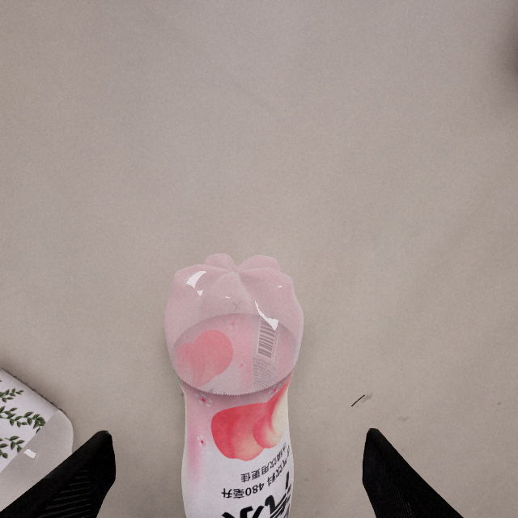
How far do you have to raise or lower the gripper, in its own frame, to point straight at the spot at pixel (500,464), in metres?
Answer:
down by 0.080
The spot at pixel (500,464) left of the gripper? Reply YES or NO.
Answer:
NO
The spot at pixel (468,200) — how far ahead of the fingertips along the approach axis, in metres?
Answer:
0.046
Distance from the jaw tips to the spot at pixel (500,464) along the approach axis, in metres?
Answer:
0.067
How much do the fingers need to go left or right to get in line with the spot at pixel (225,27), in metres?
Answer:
left by 0.007
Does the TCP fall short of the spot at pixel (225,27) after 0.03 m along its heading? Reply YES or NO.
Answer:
YES
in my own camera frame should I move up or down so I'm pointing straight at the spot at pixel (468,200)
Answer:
up
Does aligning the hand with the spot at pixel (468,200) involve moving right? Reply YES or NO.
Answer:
YES
